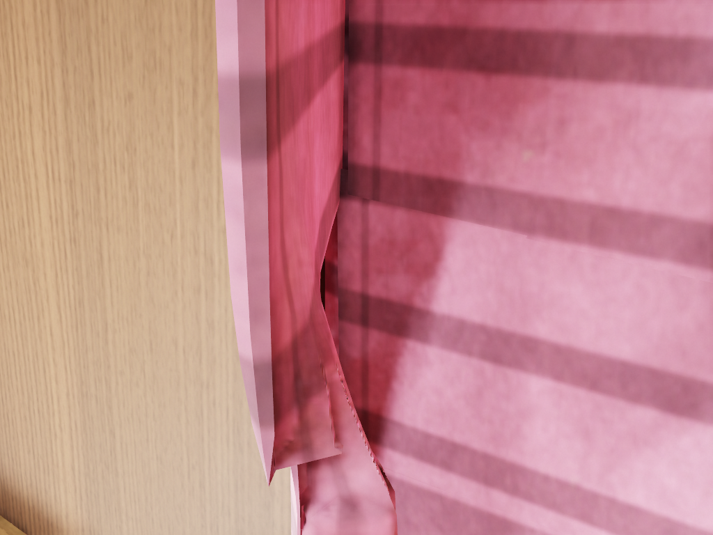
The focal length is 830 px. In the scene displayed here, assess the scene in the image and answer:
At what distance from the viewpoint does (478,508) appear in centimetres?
16.2

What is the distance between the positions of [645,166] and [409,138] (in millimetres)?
43

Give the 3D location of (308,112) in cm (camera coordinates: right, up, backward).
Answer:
(-0.6, 1.9, -10.2)

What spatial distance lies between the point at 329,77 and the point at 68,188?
0.132 metres

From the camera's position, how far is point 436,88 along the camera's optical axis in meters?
0.144

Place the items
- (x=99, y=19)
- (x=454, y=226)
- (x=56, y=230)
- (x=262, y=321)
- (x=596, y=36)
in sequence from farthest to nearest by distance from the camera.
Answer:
(x=56, y=230) > (x=99, y=19) > (x=454, y=226) > (x=596, y=36) > (x=262, y=321)

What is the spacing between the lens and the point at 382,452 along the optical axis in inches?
6.85

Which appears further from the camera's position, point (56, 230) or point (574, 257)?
point (56, 230)

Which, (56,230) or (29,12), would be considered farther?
(56,230)

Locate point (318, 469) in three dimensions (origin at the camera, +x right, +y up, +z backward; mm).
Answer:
(-4, -22, -89)

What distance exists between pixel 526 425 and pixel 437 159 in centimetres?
5.1

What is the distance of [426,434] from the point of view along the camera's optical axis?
0.543ft

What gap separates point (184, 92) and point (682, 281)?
4.82 inches

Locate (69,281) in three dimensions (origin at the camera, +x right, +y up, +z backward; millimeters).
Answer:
(-86, -4, -248)

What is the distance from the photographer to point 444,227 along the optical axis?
0.492 ft

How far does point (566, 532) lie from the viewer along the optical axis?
0.152 metres

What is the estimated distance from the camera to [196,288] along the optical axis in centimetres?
21.3

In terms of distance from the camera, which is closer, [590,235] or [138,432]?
[590,235]

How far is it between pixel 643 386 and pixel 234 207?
0.089m

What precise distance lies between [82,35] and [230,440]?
0.112 m

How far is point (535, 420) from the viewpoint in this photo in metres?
0.149

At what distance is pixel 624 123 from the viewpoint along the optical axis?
126 millimetres

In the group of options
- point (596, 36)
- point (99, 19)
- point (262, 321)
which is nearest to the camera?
point (262, 321)
